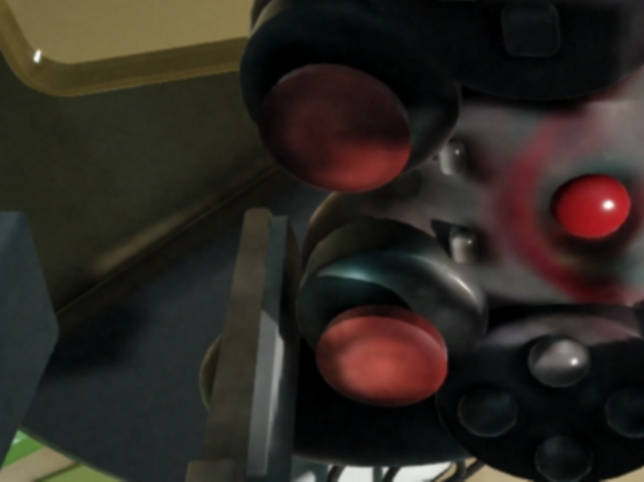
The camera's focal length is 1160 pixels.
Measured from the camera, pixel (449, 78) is 6 in away.
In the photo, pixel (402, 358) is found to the left of the gripper.
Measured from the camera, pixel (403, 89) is 6 in away.
